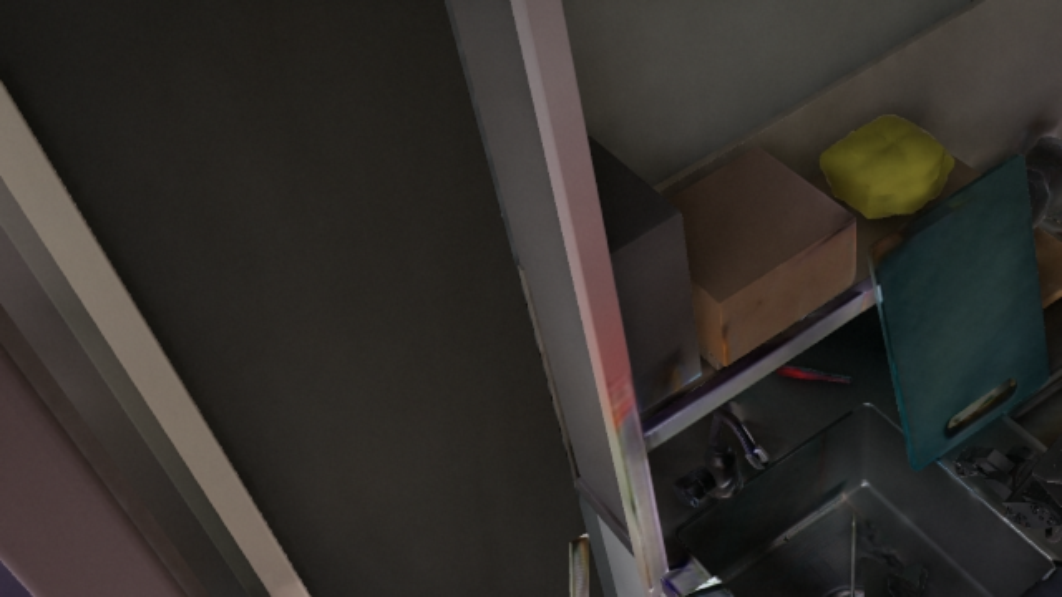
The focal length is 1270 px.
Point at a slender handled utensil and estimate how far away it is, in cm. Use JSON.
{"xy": [797, 373], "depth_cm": 182.2}
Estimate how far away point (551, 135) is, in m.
1.10
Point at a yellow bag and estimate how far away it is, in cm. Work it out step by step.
Pixel: (908, 168)
Edge pixels: (842, 200), (933, 136)
Span in the image = sqrt((933 - 842)**2 + (200 - 136)**2) = 111 px
Real span ~ 13.6 cm
Depth = focal length * real span / span in the image = 1270 * 13.6 / 111 = 155.6 cm
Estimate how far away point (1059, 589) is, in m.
1.54
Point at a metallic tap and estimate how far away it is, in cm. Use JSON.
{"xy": [725, 468], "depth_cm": 167.4}
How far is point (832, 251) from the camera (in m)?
1.45
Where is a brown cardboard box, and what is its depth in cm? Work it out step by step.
Pixel: (755, 204)
Edge pixels: (710, 174), (801, 316)
Span in the image = sqrt((801 - 710)**2 + (316 - 174)**2) = 169 px
Real span ~ 20.3 cm
Depth = focal length * real span / span in the image = 1270 * 20.3 / 169 = 152.6 cm
